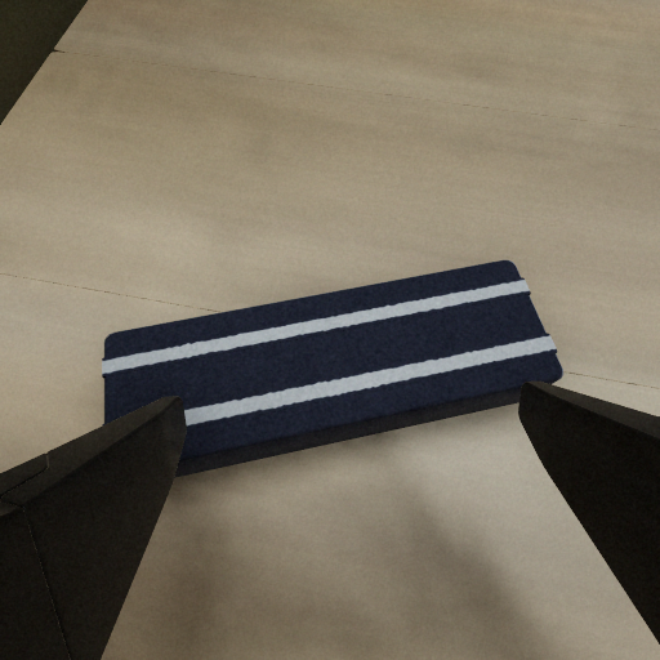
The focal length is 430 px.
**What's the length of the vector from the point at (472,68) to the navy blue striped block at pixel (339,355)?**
21.9 cm

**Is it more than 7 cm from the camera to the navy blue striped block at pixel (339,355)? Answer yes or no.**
yes

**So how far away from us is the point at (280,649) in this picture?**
14.3 cm

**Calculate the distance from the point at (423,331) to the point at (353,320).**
2.5 cm

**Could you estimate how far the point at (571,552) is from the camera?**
15.6 cm

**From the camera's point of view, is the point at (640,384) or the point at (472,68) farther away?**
the point at (472,68)

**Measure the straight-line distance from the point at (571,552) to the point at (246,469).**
12.4 cm

